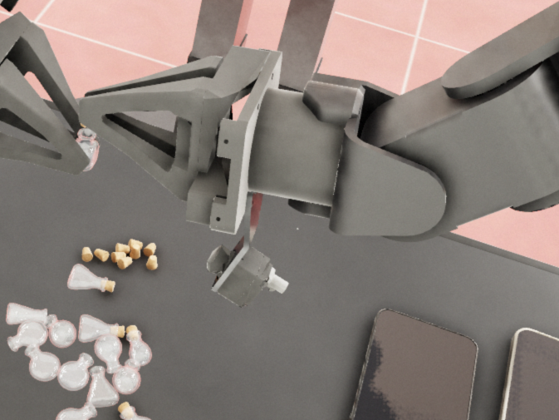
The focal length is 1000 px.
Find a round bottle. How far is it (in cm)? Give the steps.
Pixel: (25, 337)
Endpoints: (7, 339), (47, 329)
Size in the image = √((47 - 7)² + (339 - 329)²) = 41 px
Real size ≈ 2.7 cm
Depth = focal length · real size / size in the image = 1000 · 2.7 / 41 = 65.9 cm
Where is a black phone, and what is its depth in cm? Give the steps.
Pixel: (415, 353)
Endpoints: (360, 378), (470, 400)
Size in the image = √((470 - 360)² + (400 - 378)²) = 112 px
Real size ≈ 7.6 cm
Depth = focal length · real size / size in the image = 1000 · 7.6 / 112 = 67.9 cm
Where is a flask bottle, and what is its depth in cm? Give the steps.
Pixel: (100, 394)
Endpoints: (102, 366), (102, 406)
Size in the image = 406 - 366 = 40 px
Real size ≈ 2.6 cm
Depth = focal length · real size / size in the image = 1000 · 2.6 / 40 = 65.0 cm
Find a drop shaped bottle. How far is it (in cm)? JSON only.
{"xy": [143, 350], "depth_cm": 65.5}
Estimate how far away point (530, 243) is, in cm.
189.5
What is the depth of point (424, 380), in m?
0.680
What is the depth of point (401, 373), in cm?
68.1
